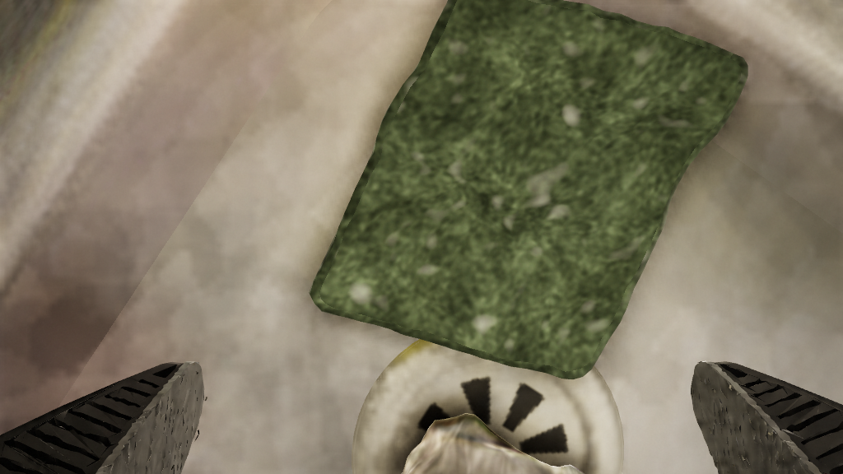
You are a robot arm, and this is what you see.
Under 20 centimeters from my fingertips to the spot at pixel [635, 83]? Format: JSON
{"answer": true}
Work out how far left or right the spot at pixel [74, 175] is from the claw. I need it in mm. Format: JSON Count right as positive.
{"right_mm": -98}
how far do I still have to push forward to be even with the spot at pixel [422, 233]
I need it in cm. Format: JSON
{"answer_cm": 3.3}
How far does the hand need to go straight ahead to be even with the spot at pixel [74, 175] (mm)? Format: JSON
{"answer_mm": 53}
